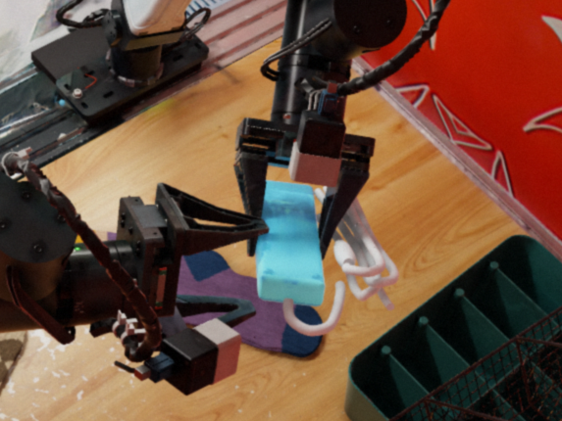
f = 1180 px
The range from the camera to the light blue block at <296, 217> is 94.3 centimeters.
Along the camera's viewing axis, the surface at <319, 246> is 91.2 centimeters out.
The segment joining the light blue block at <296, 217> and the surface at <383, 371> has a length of 39.0 centimeters.
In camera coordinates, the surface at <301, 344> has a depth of 132.3 centimeters.
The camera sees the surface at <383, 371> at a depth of 128.0 centimeters.
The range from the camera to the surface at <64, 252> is 71.0 centimeters.
